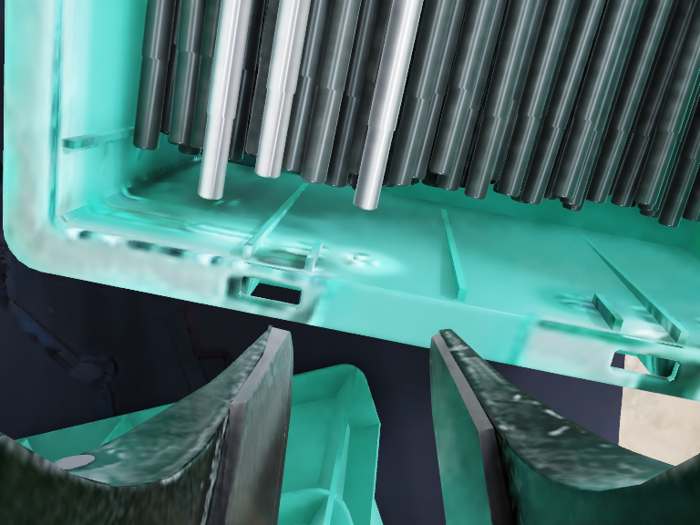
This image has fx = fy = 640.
My fingers vs the silver metal rod at (277, 77): how far apart, left to right?
1. right: 2.7 centimetres 2. left: 2.7 centimetres
2
Sideways, where's the point at (98, 174) compared to the fingertips?
1. left: 9.7 centimetres 2. right: 9.7 centimetres
1
Along the line the hand is pointing, how far ahead of the fingertips does the point at (98, 174) lie?
1. 9.6 centimetres 2. 6.2 centimetres
1
From the TCP, which is closer: the point at (572, 132) or the point at (322, 17)?
1. the point at (322, 17) 2. the point at (572, 132)
1
